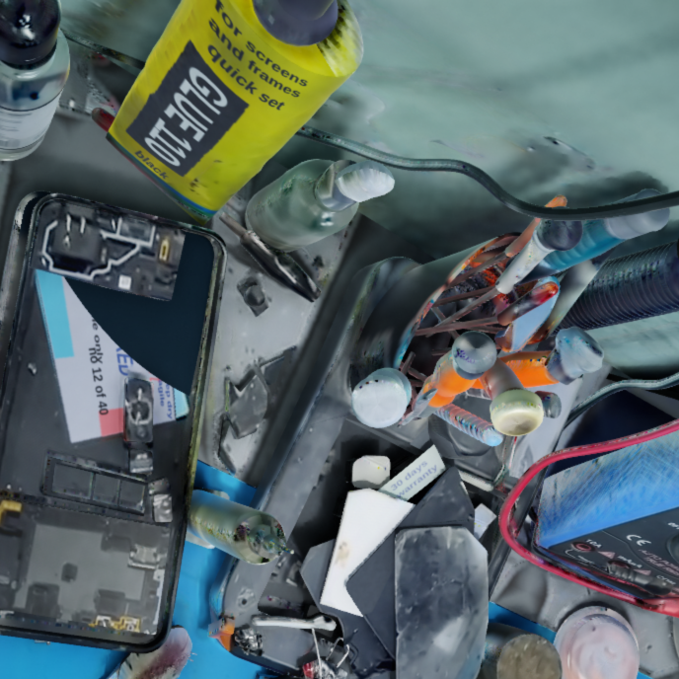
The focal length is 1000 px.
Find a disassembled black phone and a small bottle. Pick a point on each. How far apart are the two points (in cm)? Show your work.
Disassembled black phone: at (52, 374), depth ≈ 38.1 cm
Small bottle: at (293, 200), depth ≈ 36.8 cm
Difference in the image plane ≈ 11.1 cm
Depth difference = 38.1 - 36.8 = 1.3 cm
Distance = √(difference in the image plane² + depth difference²) = √(11.1² + 1.3²) = 11.2 cm
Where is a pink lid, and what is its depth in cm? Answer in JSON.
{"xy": [606, 641], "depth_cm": 45.9}
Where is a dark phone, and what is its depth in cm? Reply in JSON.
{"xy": [140, 327], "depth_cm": 39.2}
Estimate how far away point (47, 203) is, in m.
0.380
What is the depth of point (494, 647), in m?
0.427
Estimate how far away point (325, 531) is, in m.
0.420
